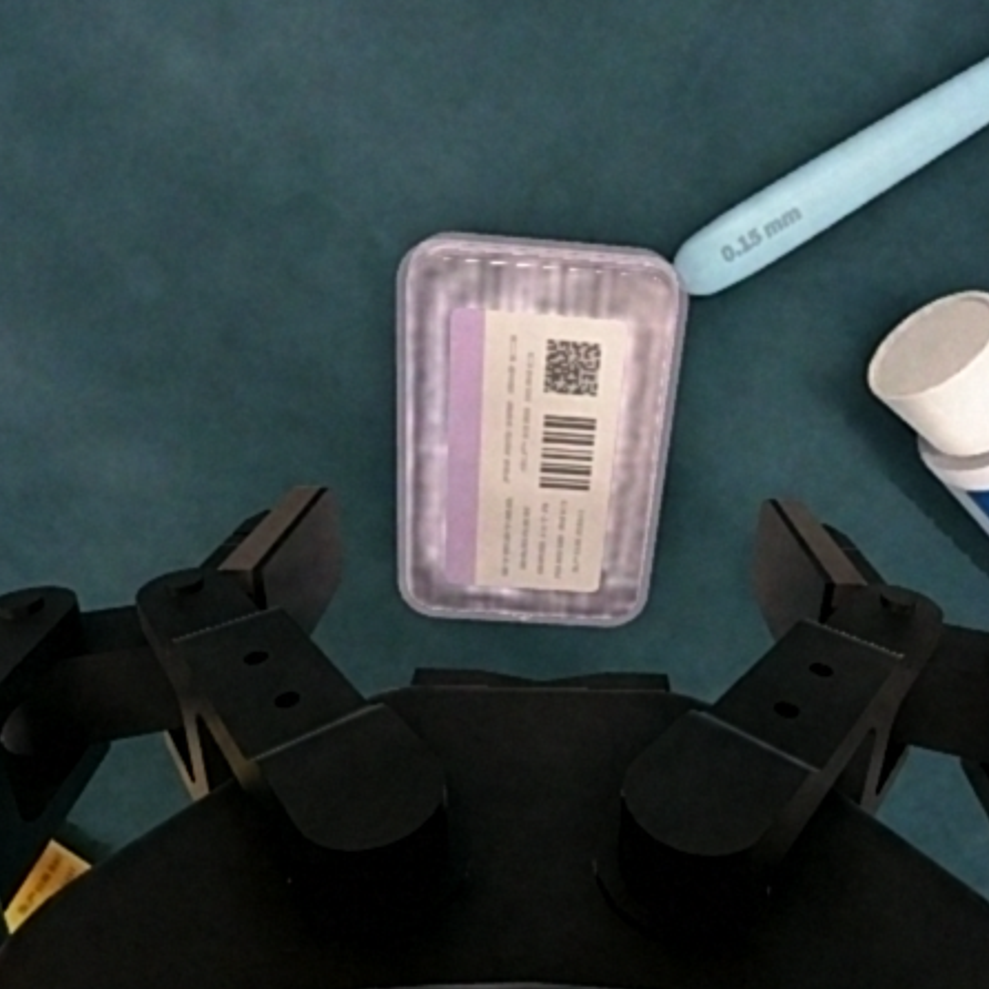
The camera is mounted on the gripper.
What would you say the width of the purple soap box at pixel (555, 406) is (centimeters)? Around 6.4 centimeters across.
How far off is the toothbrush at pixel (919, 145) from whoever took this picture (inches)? The camera is 6.5 inches from the toothbrush at pixel (919, 145).
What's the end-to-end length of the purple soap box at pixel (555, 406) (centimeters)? My estimate is 9.4 centimeters.
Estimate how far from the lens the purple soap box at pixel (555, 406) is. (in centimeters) It's about 16.7 centimeters away.
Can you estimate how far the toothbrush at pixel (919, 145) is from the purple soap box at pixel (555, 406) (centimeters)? Around 10.2 centimeters, point to point.
